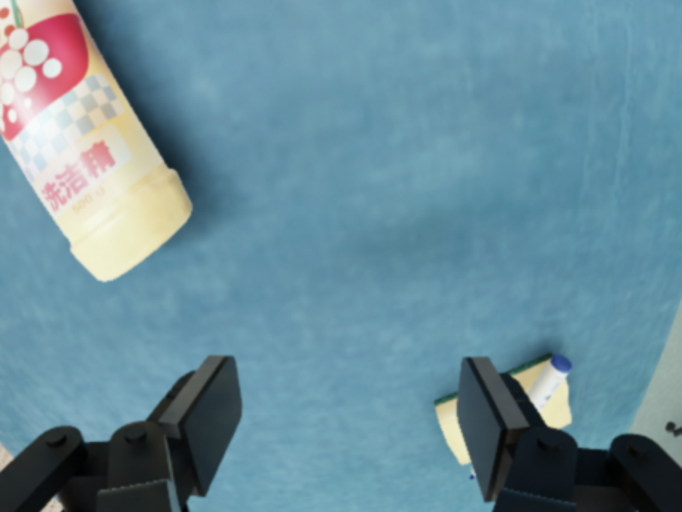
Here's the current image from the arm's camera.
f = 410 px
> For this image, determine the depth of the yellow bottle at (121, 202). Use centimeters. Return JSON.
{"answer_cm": 14.5}
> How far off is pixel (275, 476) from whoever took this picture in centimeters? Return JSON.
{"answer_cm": 31.7}
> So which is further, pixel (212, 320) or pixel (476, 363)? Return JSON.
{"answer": "pixel (212, 320)"}
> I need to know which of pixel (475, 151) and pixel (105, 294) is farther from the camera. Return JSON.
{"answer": "pixel (105, 294)"}
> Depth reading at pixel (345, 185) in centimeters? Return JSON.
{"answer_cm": 20.1}
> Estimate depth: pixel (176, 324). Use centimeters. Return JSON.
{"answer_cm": 23.8}
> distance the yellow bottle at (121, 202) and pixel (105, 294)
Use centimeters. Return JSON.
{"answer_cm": 11.2}
